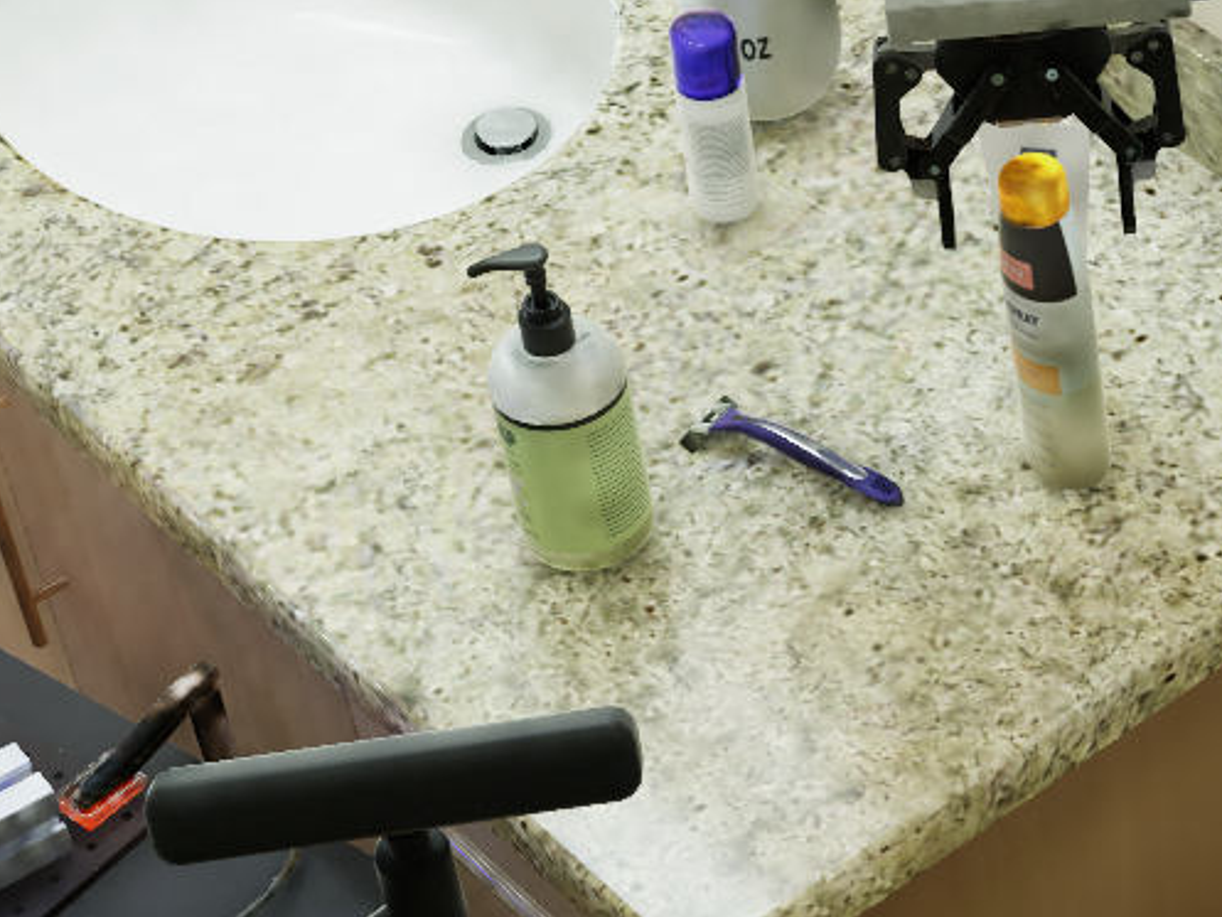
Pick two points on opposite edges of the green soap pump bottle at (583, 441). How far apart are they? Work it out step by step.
Physical size ~ 6.7 cm
Endpoints: (504, 457), (638, 431)
Size in the image = sqrt((638 - 504)**2 + (457 - 431)**2) = 136 px
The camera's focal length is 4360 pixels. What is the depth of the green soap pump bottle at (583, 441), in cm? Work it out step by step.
Distance = focal length * physical size / size in the image = 4360 * 6.7 / 136 = 214.8 cm
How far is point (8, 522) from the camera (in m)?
2.62
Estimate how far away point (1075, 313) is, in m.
2.11
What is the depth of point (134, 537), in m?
2.43
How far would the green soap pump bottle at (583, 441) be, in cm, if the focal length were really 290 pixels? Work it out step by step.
Distance = focal length * physical size / size in the image = 290 * 6.7 / 136 = 14.3 cm
